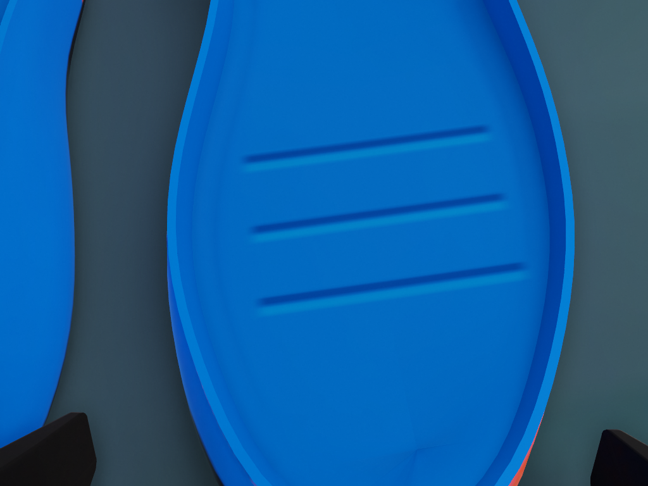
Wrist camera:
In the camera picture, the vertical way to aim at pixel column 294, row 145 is up.
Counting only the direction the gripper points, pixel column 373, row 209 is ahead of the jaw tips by 35 mm.
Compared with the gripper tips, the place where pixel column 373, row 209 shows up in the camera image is higher.
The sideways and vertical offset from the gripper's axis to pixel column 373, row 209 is 7 mm right and 37 mm up.
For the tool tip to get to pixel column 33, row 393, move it 63 mm left, 6 mm up and 6 mm forward.
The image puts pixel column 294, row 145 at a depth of 126 mm.
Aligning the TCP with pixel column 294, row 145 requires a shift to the left.
